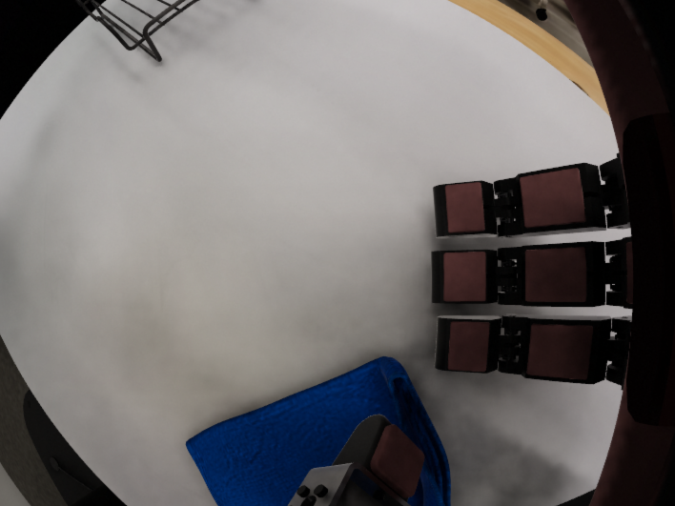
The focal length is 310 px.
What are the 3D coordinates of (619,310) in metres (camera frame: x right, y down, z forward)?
(0.209, 0.043, 0.163)

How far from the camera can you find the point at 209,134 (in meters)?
0.187

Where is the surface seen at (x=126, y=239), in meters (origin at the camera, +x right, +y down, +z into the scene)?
(-0.138, -0.009, 0.173)

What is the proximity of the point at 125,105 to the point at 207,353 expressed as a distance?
205mm

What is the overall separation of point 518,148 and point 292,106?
6.22 inches

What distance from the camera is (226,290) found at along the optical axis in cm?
16.7

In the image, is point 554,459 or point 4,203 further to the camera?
point 4,203

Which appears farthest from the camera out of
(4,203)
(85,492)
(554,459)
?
(85,492)

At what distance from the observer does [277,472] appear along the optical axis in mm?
135

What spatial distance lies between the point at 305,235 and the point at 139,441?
0.567 ft

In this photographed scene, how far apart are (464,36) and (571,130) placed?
119 mm

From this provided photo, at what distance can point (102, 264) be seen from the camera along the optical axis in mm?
170

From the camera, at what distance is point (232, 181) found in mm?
180

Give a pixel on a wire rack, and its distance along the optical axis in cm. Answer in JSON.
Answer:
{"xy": [120, 39], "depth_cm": 15.6}

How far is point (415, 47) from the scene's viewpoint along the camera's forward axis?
0.202m

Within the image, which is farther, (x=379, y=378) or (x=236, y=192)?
(x=236, y=192)

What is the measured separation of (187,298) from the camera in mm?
166

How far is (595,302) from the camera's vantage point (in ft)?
0.329
